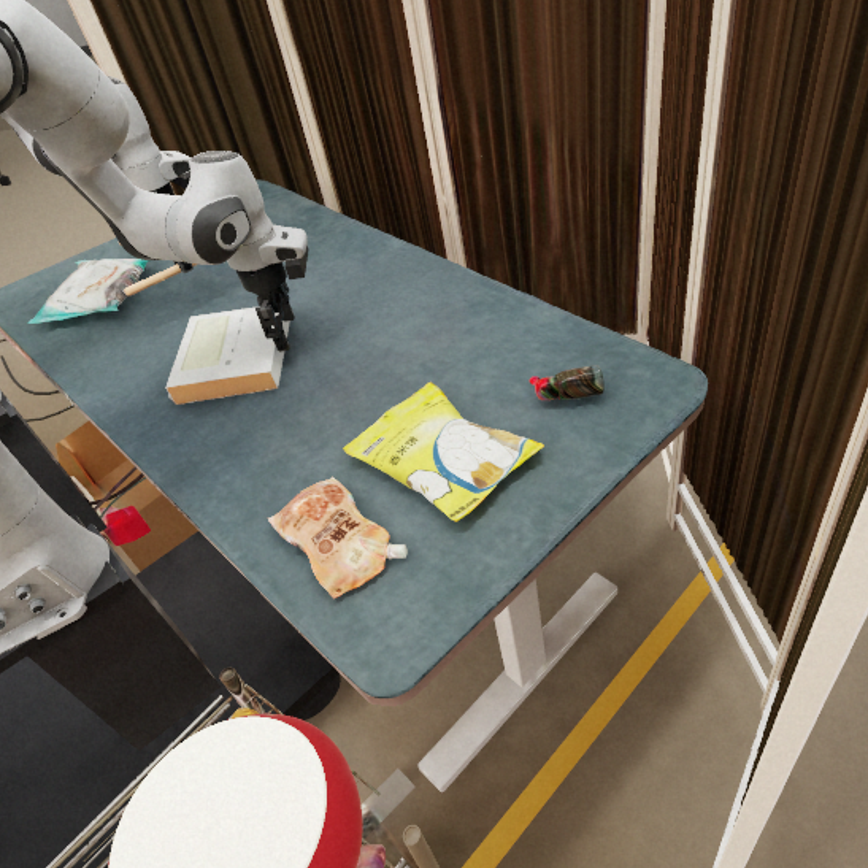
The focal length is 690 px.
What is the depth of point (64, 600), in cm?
87.8
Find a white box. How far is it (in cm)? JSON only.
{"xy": [254, 359], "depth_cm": 119.4}
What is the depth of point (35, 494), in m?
0.835
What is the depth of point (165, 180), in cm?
120.8
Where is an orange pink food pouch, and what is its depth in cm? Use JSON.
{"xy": [348, 553], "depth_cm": 90.6}
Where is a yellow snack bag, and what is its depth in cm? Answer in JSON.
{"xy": [460, 483], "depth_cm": 95.8}
